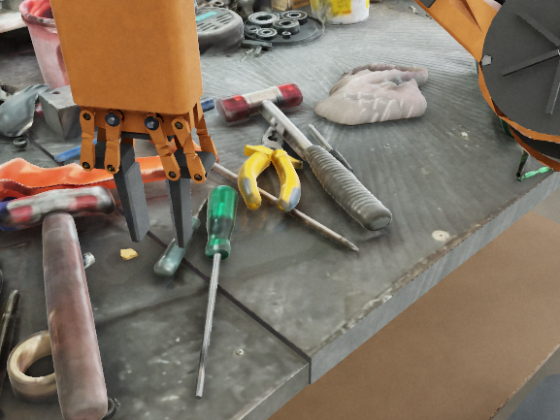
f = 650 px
Say the depth of the brown handled hammer at (64, 336). (Unit: inches) Answer in a sentence.
Answer: The depth of the brown handled hammer at (64, 336) is 17.5 inches.
Say the depth of point (269, 136). (Unit: inches) Answer in a sentence.
Answer: The depth of point (269, 136) is 27.7 inches.
Say the depth of point (312, 412). (Unit: inches) Answer in a sentence.
Answer: The depth of point (312, 412) is 53.4 inches.
Say the depth of point (540, 274). (Unit: inches) Answer in a sentence.
Answer: The depth of point (540, 274) is 66.3 inches.
Say the depth of point (363, 210). (Unit: inches) Answer in a sentence.
Answer: The depth of point (363, 210) is 22.4 inches.
